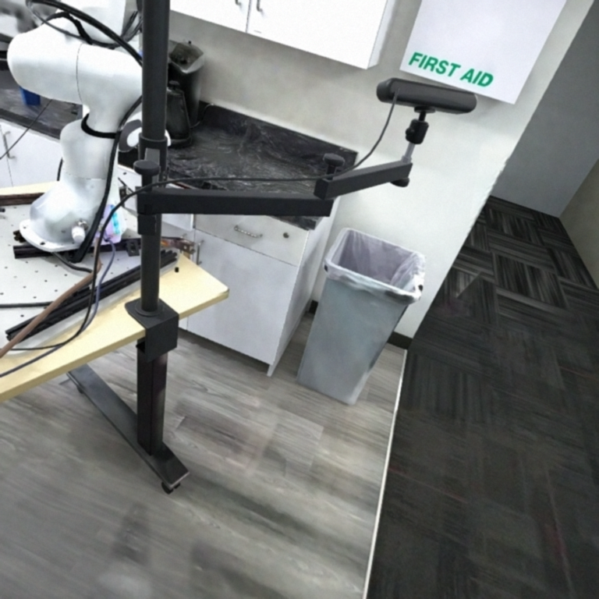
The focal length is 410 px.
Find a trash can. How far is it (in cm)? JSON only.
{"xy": [359, 329], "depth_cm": 167.2}
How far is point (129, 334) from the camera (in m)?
0.788
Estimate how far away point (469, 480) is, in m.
1.754
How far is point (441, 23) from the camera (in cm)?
141.3
